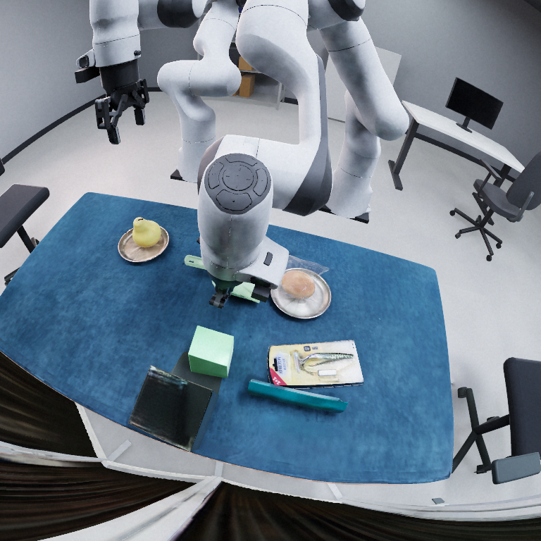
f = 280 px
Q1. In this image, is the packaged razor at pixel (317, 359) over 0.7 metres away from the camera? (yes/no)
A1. no

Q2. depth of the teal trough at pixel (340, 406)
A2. 0.426 metres

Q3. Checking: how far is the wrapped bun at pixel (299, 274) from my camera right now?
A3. 0.608 metres

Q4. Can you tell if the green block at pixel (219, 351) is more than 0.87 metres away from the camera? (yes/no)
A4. no

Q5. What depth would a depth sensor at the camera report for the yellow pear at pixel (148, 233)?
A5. 0.631 metres

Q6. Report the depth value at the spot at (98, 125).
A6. 0.397 metres

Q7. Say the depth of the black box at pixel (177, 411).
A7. 0.361 metres

